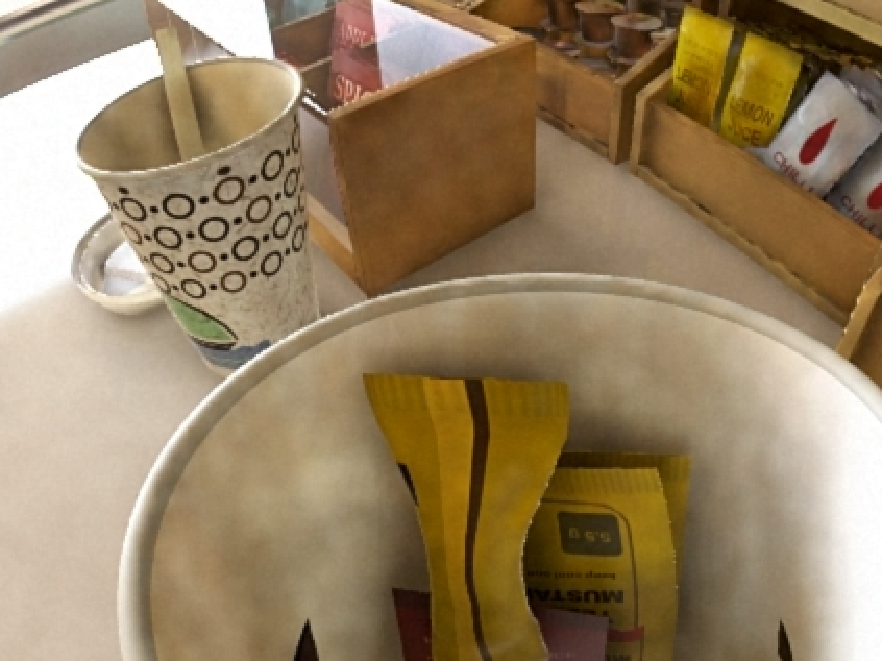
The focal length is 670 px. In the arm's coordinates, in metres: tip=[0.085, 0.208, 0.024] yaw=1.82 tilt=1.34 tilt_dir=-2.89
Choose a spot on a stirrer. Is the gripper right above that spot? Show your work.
Stirrer: at (180, 78)
Spot straight below the gripper: (541, 601)
Offset right in the image: about -0.144 m
Offset up in the image: about 0.182 m
Image right, in the arm's axes = (cos(yaw), sin(yaw)) = (cos(1.82), sin(1.82)) = (-0.247, 0.969)
Image up, in the arm's axes = (-sin(yaw), cos(yaw)) = (-0.969, -0.247)
Move = offset right * image right + offset up * image up = -0.144 * (-0.247, 0.969) + 0.182 * (-0.969, -0.247) = (-0.141, -0.184) m
Target = tip + move = (0.085, 0.208) + (-0.141, -0.184) = (-0.056, 0.024) m
Length of the move = sqrt((-0.141)^2 + (-0.184)^2) = 0.232 m
Lined up (within 0.02 m)? 0.232 >= 0.02, so no
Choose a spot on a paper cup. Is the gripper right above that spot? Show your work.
Paper cup: at (184, 232)
Spot straight below the gripper: (541, 601)
Offset right in the image: about -0.117 m
Offset up in the image: about 0.113 m
Image right, in the arm's axes = (cos(yaw), sin(yaw)) = (cos(1.82), sin(1.82)) = (-0.247, 0.969)
Image up, in the arm's axes = (-sin(yaw), cos(yaw)) = (-0.969, -0.247)
Move = offset right * image right + offset up * image up = -0.117 * (-0.247, 0.969) + 0.113 * (-0.969, -0.247) = (-0.081, -0.141) m
Target = tip + move = (0.085, 0.208) + (-0.081, -0.141) = (0.004, 0.067) m
Length of the move = sqrt((-0.081)^2 + (-0.141)^2) = 0.163 m
Lined up (within 0.02 m)? 0.163 >= 0.02, so no
